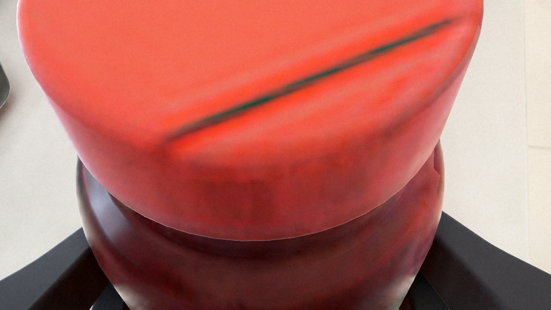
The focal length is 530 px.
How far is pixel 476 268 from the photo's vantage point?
0.073 metres

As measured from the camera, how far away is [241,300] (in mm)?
62

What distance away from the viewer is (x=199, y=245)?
0.061 meters

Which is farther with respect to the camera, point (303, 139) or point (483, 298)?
point (483, 298)

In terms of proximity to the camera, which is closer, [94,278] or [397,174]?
[397,174]

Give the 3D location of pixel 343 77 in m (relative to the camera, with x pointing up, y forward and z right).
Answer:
(0.007, 0.045, 0.006)

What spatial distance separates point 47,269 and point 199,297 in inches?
1.10

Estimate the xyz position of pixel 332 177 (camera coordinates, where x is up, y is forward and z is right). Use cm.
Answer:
(-0.2, 4.5, 0.5)

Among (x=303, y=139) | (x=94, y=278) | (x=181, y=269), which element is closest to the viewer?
(x=303, y=139)

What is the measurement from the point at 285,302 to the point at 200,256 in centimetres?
1.1

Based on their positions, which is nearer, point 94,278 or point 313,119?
point 313,119

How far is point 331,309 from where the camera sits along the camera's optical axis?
0.212 ft

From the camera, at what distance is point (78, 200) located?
0.244 feet

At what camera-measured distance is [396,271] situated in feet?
0.221

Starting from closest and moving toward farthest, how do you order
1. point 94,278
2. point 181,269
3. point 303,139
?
point 303,139 < point 181,269 < point 94,278

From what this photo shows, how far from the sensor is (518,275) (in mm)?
70

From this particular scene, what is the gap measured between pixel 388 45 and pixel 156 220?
28mm

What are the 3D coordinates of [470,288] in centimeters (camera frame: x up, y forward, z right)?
(-1.8, 7.2, 2.6)

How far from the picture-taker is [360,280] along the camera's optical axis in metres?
0.064

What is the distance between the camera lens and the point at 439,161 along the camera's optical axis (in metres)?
0.075

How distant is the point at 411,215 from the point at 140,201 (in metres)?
0.035
